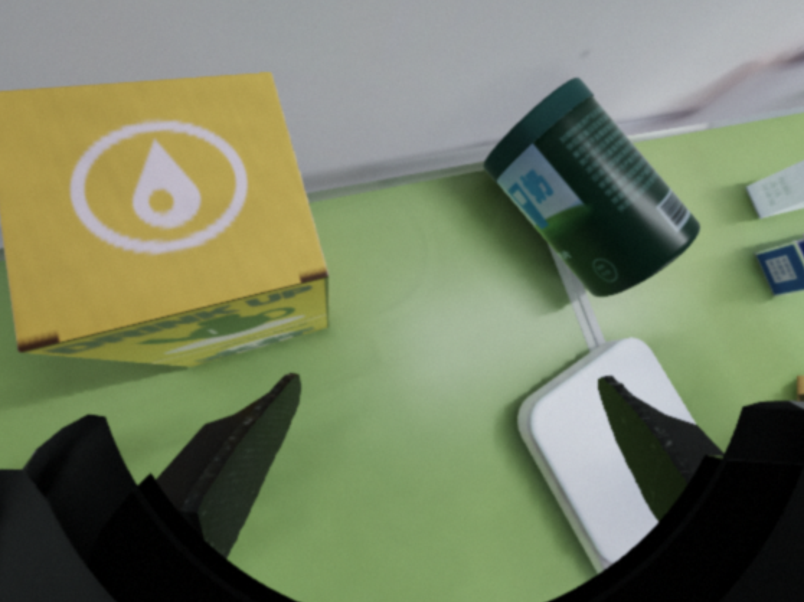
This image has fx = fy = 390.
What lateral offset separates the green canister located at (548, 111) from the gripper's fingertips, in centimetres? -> 7.7 centimetres right
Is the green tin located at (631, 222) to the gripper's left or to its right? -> Right
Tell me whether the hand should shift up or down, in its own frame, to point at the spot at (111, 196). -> Up
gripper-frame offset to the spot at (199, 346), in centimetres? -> 13.0 centimetres left / 2.0 centimetres down / 5.3 centimetres forward
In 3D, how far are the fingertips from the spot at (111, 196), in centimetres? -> 13.6 centimetres
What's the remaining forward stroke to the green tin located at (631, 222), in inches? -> 6.1 inches
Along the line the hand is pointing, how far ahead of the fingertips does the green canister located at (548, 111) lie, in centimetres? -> 17.6 centimetres
